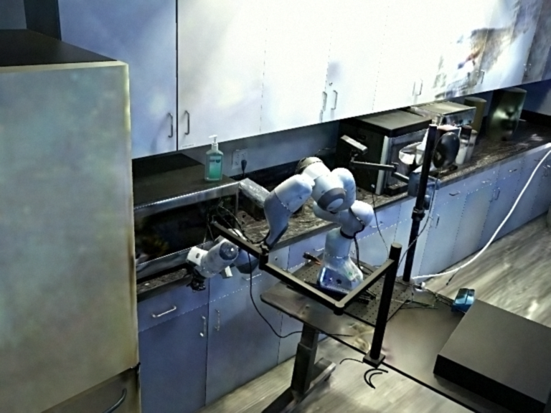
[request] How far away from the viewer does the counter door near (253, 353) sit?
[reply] 2.80 m
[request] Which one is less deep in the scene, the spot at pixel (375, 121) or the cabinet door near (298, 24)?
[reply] The cabinet door near (298, 24)
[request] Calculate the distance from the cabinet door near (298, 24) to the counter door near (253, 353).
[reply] 1.70 m
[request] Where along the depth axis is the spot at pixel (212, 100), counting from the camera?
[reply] 2.36 m
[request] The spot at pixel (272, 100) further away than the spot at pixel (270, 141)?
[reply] Nope
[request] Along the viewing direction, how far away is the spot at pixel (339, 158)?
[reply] 3.40 m
